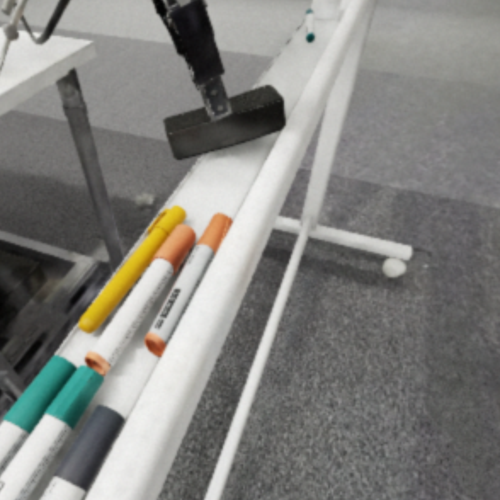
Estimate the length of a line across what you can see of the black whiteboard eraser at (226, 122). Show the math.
True size ≈ 12.2 cm
Endpoints: (168, 142), (283, 104)
Size in pixels = sqrt((283 - 168)^2 + (142 - 104)^2) = 121 px
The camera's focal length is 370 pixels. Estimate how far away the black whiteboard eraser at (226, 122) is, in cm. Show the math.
Distance = focal length * true size / size in pixels = 370 * 12.2 / 121 = 37.3 cm
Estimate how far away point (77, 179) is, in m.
1.731
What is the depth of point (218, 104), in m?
0.340
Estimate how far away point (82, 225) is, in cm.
152.4
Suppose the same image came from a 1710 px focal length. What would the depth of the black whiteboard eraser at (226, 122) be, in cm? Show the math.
Distance = focal length * true size / size in pixels = 1710 * 12.2 / 121 = 172.4 cm
